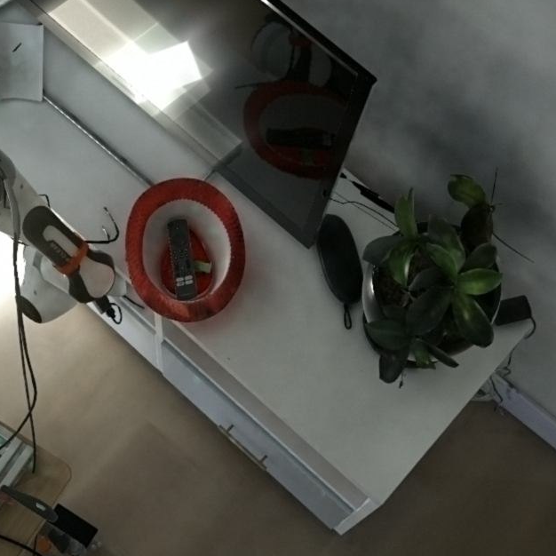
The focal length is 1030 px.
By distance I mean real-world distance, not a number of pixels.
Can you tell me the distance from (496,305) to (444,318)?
0.24m

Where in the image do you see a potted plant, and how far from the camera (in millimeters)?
(424,291), 1480 millimeters

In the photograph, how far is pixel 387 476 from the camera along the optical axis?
1.82 metres

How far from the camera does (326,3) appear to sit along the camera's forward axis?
68.51 inches

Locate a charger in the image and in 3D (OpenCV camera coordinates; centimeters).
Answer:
(513, 306), at (43.8, 5.4, 191.1)

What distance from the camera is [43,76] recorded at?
6.654 feet

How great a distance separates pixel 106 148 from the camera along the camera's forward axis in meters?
1.98

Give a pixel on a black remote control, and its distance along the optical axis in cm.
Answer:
[184,273], 186.3 cm

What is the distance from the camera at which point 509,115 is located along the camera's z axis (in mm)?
1628

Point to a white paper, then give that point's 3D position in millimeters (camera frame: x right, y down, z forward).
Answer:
[27,70], at (-490, -405, 2012)

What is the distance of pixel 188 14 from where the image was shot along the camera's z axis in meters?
1.59

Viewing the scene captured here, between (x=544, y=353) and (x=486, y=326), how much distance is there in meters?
0.78

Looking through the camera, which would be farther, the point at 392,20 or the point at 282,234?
the point at 282,234

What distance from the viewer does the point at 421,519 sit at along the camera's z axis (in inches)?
94.55

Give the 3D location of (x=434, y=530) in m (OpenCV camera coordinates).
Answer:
(0.365, 0.588, 2.395)

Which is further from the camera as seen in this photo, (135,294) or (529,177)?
(135,294)

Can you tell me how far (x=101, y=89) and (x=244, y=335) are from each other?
575mm

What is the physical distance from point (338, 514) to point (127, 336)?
0.62 metres

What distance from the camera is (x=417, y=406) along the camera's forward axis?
1.86 meters

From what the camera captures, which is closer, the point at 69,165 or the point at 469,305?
the point at 469,305

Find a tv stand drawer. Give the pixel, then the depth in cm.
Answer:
(309, 483), 206.5 cm

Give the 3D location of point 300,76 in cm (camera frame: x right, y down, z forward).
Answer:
(3.3, -29.1, 149.0)
